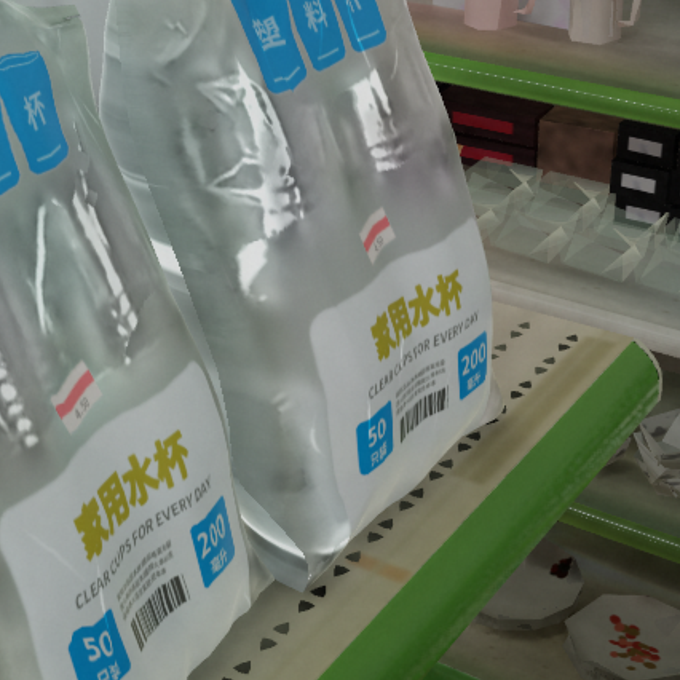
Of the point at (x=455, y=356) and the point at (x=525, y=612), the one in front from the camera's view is the point at (x=455, y=356).
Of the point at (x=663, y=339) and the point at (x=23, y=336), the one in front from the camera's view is the point at (x=23, y=336).
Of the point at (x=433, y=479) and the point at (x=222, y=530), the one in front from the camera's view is the point at (x=222, y=530).
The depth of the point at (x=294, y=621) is 58.6 cm.
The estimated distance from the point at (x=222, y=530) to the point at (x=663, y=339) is 142.9 cm.
